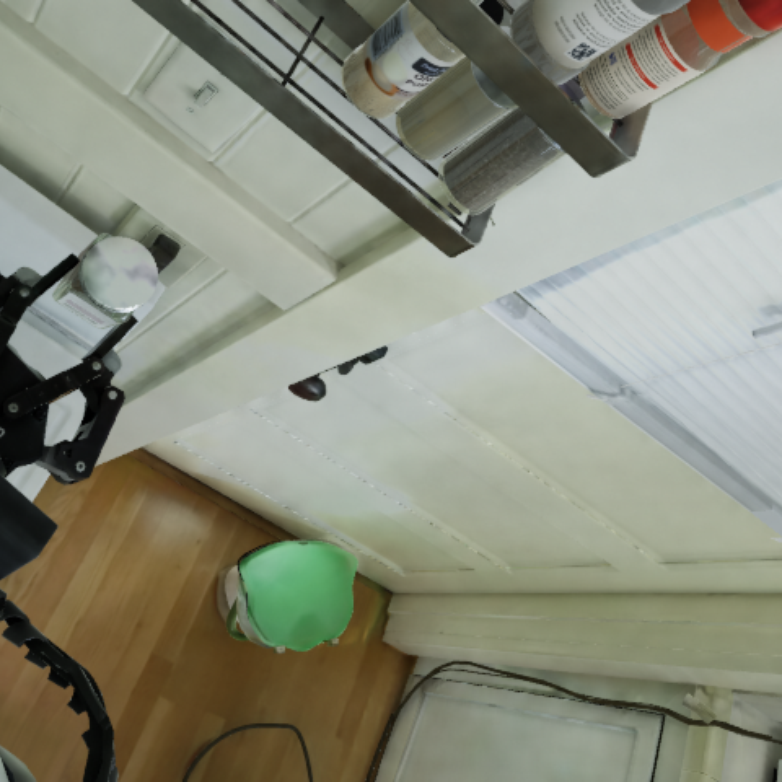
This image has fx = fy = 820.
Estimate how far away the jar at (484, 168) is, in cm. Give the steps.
True span ≈ 7.3 cm
Opposite edges: (446, 195), (540, 131)
Span in pixels = sqrt((540 - 446)^2 + (195 - 131)^2) = 114 px
Distance = focal length * true span / span in pixels = 820 * 7.3 / 114 = 52.5 cm
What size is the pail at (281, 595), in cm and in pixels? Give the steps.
True span ≈ 29.1 cm
Opposite edges: (226, 598), (351, 593)
Span in pixels = sqrt((351 - 226)^2 + (598 - 593)^2) = 125 px
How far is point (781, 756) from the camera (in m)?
1.45
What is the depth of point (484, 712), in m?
1.83
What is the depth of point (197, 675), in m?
1.81
